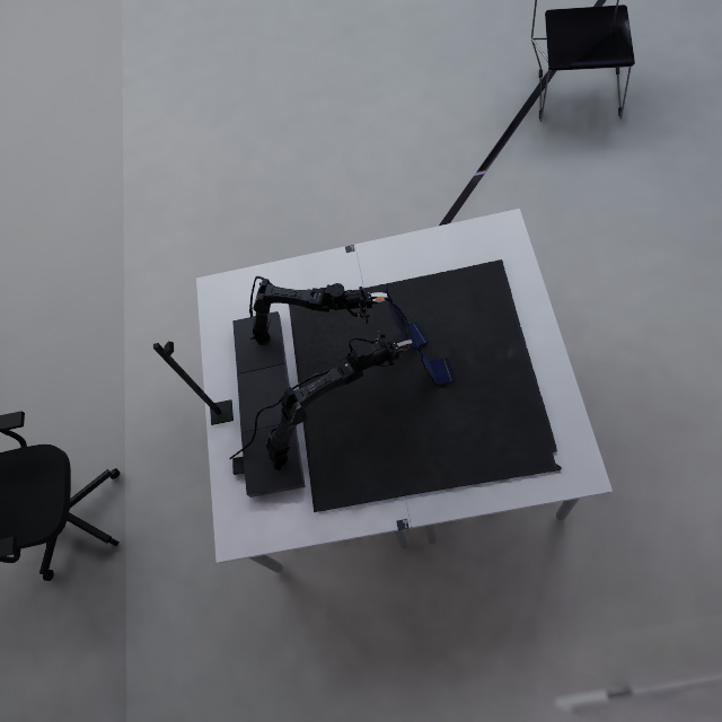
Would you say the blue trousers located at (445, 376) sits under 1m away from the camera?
no

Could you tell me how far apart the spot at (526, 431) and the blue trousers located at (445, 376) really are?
Approximately 0.40m.

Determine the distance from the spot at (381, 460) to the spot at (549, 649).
That's roughly 1.21m.

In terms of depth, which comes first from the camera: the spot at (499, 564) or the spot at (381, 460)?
The spot at (381, 460) is in front.

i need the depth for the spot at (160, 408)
It's 3.78m away.

